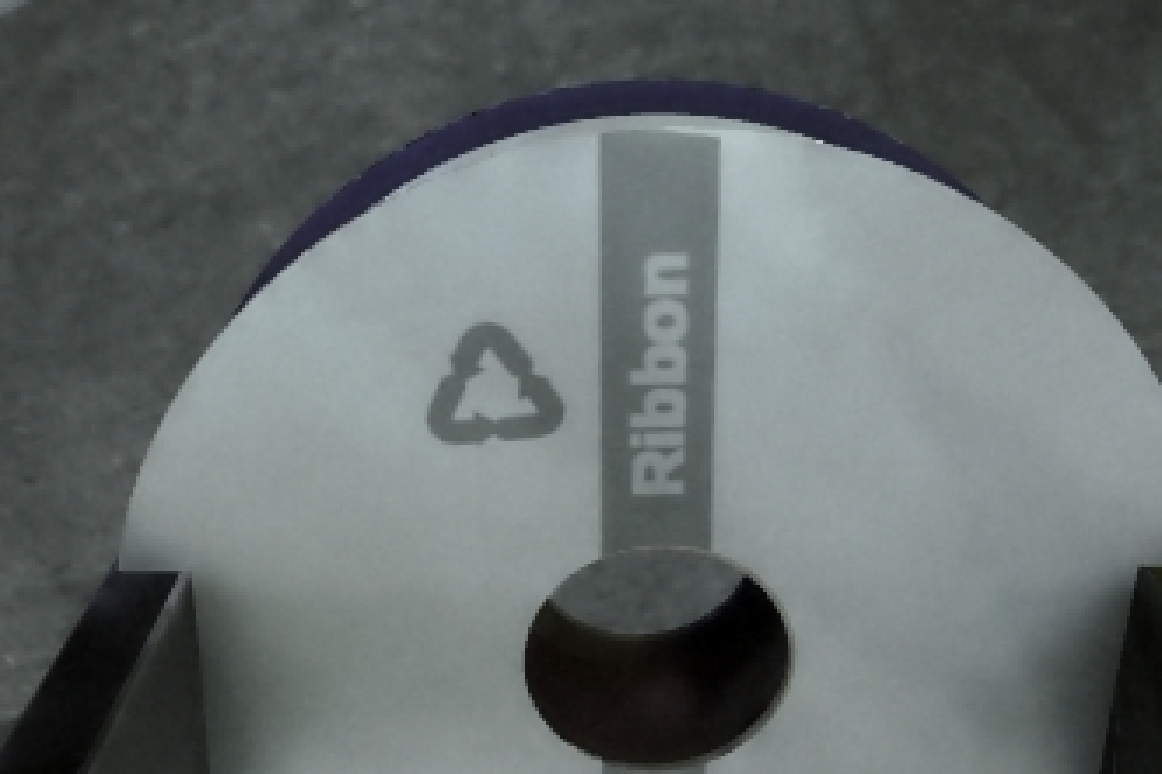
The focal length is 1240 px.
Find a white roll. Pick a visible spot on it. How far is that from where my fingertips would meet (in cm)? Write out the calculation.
Where the fingertips would meet: pixel (636, 551), depth ≈ 11.7 cm
White roll: pixel (358, 562), depth ≈ 9.3 cm
Forward = object depth − fingertip depth = 9.3 − 11.7 = -2.4 cm
Right of the fingertips ≈ -2.3 cm
Down from the fingertips ≈ -0.3 cm
Total distance = √(forward² + right² + down²) = √((-2.4)² + (-2.3)² + (-0.3)²) = 3.3 cm
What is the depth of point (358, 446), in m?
0.089
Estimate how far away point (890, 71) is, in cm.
17.3
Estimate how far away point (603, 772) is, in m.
0.100
